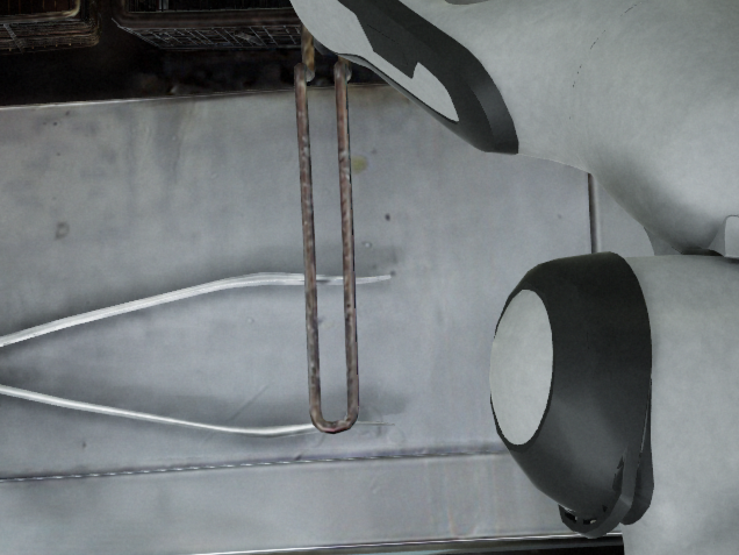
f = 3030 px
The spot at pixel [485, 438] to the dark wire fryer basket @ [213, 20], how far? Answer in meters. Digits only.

0.30

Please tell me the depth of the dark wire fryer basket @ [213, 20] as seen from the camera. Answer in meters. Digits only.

1.82

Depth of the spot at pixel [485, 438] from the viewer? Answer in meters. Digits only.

1.86

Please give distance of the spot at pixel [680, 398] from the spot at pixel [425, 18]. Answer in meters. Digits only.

0.30

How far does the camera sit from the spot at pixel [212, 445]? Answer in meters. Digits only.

1.86

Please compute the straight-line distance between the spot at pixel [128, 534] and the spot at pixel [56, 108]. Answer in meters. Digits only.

0.27

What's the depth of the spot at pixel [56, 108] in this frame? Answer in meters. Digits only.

1.91

